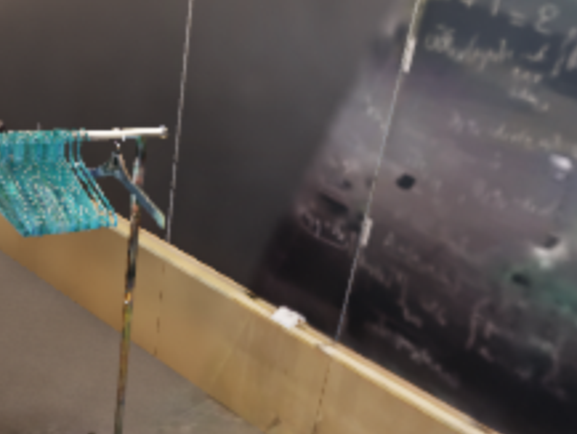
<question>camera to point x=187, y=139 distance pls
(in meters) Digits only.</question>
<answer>3.42</answer>
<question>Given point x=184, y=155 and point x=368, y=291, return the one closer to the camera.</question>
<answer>point x=368, y=291</answer>
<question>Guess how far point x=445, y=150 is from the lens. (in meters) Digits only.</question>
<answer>2.63</answer>
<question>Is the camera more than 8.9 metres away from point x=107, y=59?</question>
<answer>No.</answer>
